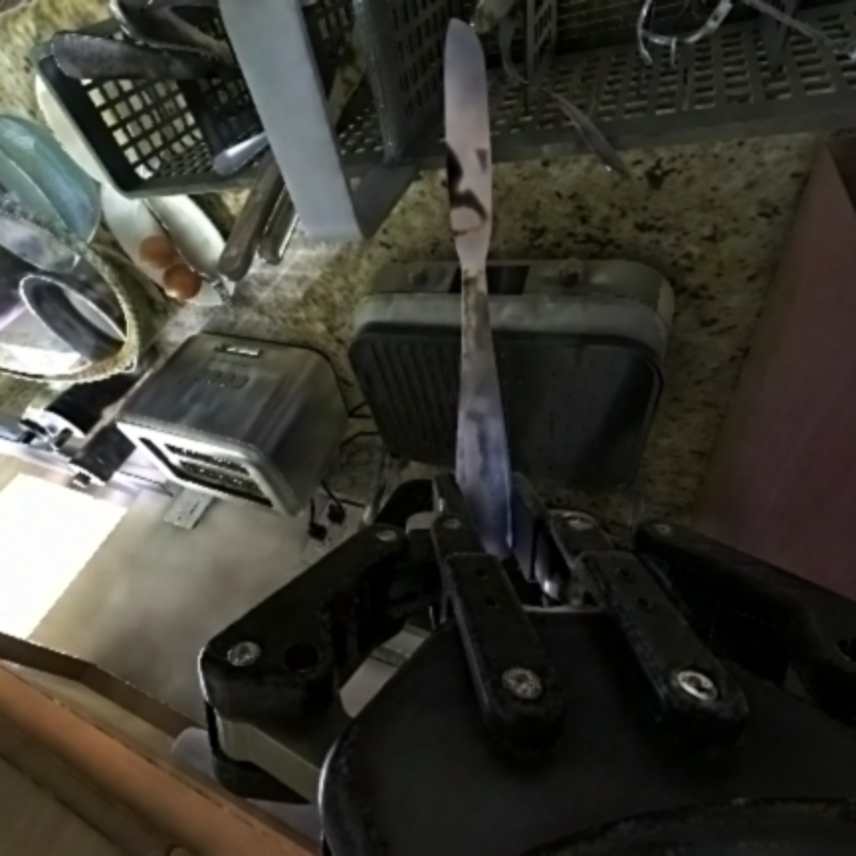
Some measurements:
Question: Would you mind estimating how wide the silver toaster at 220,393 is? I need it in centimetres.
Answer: 28.7 cm

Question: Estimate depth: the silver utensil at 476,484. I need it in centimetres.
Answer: 15.2 cm

